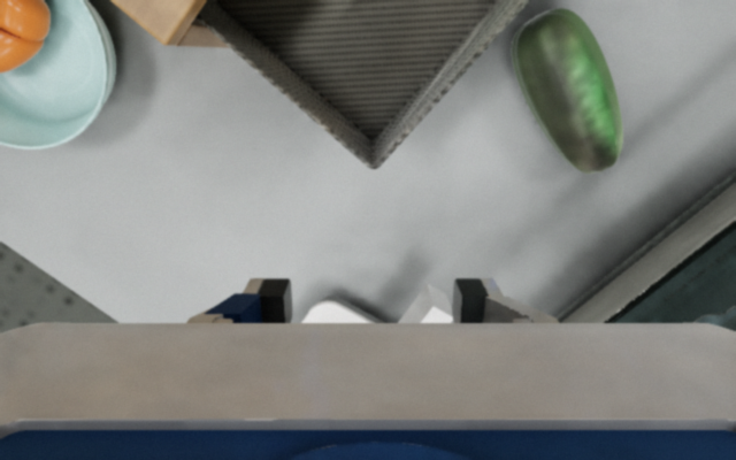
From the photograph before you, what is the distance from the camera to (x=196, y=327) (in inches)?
4.82

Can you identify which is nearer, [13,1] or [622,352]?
[622,352]

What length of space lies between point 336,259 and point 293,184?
76 millimetres

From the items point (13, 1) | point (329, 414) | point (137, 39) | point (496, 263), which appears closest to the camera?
point (329, 414)

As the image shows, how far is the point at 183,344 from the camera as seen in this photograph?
0.114 m

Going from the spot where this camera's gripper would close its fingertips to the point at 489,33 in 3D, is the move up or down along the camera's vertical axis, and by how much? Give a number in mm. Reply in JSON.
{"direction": "up", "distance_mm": 113}

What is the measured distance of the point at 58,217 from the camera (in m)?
0.400

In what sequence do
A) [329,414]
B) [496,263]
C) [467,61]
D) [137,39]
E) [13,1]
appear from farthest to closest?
[496,263] > [137,39] > [13,1] > [467,61] > [329,414]

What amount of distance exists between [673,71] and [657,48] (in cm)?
2.3

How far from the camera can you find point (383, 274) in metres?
0.420

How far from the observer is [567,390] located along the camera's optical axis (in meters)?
0.099

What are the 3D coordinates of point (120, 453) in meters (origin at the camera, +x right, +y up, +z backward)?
(-0.046, -0.041, -0.086)

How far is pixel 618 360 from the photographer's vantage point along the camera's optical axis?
10.8 cm

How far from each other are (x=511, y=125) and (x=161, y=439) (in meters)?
0.346

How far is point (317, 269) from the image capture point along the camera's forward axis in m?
0.418

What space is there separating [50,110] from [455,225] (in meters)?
0.336

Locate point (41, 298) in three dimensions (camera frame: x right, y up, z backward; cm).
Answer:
(-97.6, -20.5, -140.0)

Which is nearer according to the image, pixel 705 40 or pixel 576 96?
pixel 576 96

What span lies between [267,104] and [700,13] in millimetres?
331

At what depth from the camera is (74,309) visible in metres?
1.414

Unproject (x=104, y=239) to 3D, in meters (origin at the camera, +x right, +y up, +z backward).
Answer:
(-0.230, -0.009, -0.407)

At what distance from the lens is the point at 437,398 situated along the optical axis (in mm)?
96

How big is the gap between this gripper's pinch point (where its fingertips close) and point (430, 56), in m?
0.159

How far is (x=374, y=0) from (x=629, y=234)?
29.8 cm

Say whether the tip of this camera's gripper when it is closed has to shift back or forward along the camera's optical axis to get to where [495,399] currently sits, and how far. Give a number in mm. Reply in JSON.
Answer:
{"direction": "back", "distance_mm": 82}

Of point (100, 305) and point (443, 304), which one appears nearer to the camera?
point (443, 304)

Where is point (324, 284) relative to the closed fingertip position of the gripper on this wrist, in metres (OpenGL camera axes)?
(-0.040, -0.025, -0.246)
